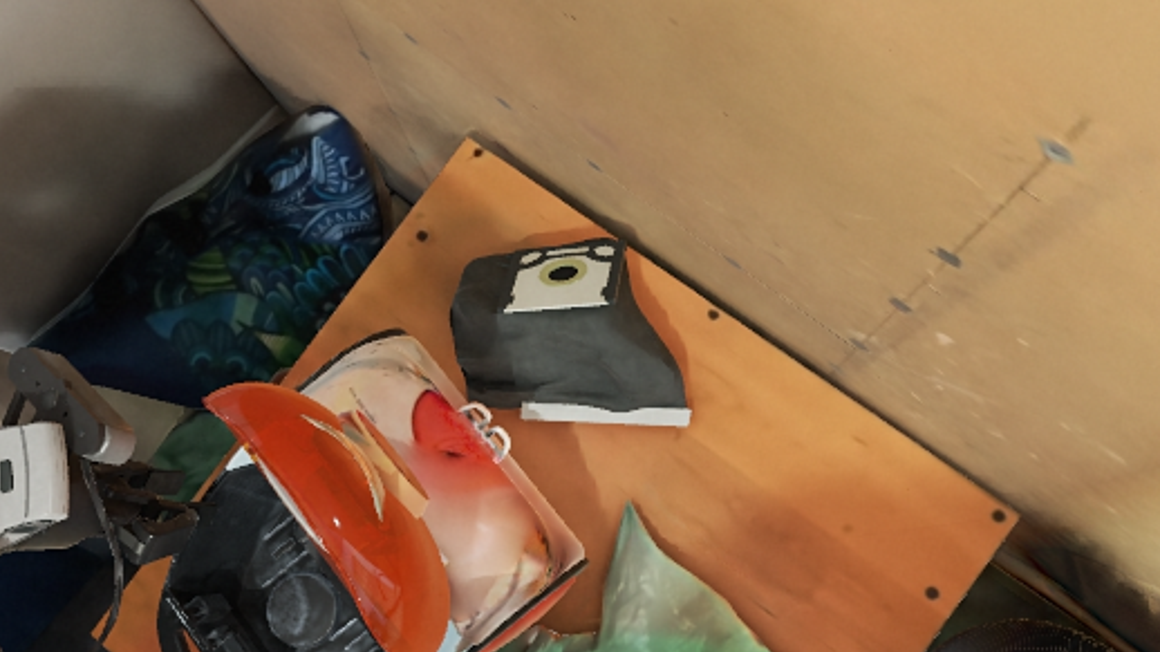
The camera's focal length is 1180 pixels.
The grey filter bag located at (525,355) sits 98.2 centimeters from the camera.
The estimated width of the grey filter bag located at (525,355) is 16.8 centimeters.
